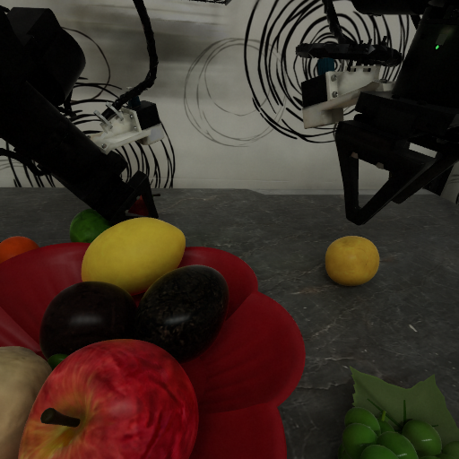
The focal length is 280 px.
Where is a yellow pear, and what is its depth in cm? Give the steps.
Position in the image: (350, 265)
Endpoints: (352, 235), (352, 285)
Size in pixels = 285 - 235 = 50 px
Real size: about 5.3 cm
Distance = focal length * real size / size in pixels = 280 * 5.3 / 50 = 29.7 cm
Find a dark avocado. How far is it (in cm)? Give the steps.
Position in the image: (191, 304)
Endpoints: (147, 289), (221, 330)
Size in pixels = sqrt((221 - 147)^2 + (330 - 289)^2) = 85 px
Real size: about 5.7 cm
Distance = focal length * real size / size in pixels = 280 * 5.7 / 85 = 18.8 cm
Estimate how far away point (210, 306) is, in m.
0.183
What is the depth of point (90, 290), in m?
0.181
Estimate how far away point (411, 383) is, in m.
0.209
